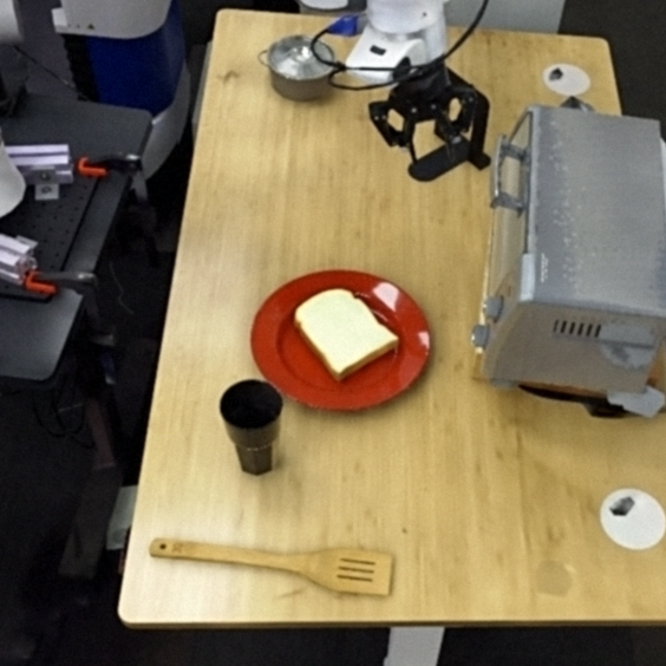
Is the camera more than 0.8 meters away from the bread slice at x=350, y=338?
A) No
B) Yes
B
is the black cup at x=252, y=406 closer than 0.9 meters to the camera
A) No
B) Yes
A
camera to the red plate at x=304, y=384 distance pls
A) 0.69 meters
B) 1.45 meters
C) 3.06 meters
B
